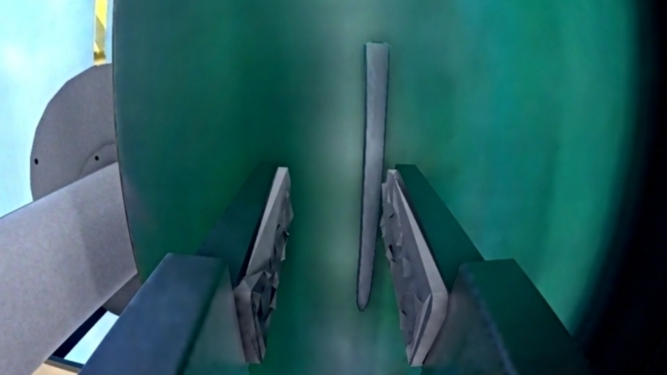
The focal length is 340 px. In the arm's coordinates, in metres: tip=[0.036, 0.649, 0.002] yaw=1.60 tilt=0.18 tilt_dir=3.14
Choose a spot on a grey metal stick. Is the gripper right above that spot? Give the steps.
Grey metal stick: at (372, 56)
Where the gripper would land: (334, 175)
Gap right in the picture ~ 0.009 m
Gap up in the picture ~ 0.033 m
Picture right, in the arm's axes = (cos(yaw), sin(yaw)) = (cos(1.60), sin(1.60)) = (-0.029, 1.000)
Picture up, in the arm's axes = (-sin(yaw), cos(yaw)) = (-1.000, -0.029)
Move = gap right * picture right + gap up * picture up = 0.009 * (-0.029, 1.000) + 0.033 * (-1.000, -0.029) = (-0.033, 0.008) m
New position = tip + move = (0.036, 0.649) + (-0.033, 0.008) = (0.003, 0.657) m
Distance to move = sqrt((-0.033)**2 + 0.008**2) = 0.034 m
Lined up (within 0.02 m)? 0.034 >= 0.02, so no
